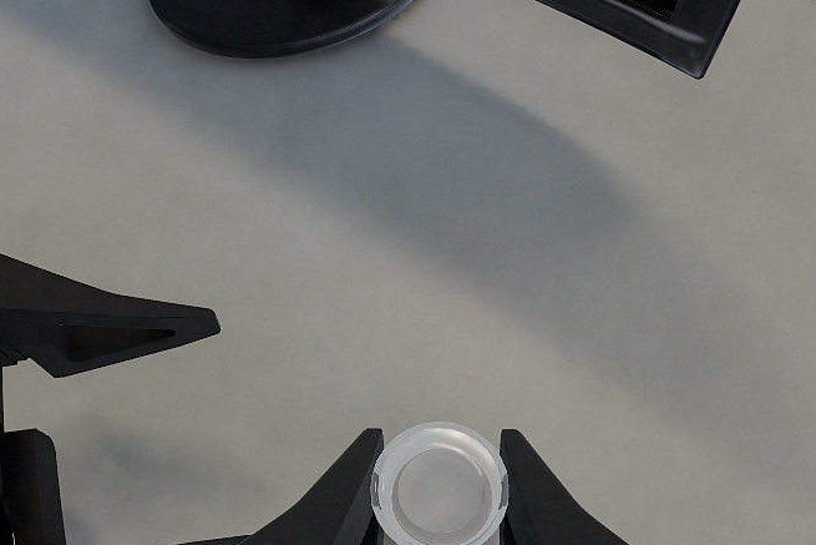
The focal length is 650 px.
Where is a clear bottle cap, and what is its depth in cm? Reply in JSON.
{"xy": [461, 480], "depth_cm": 9.4}
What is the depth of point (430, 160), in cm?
33.8
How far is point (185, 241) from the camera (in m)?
0.317
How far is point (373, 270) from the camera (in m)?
0.312
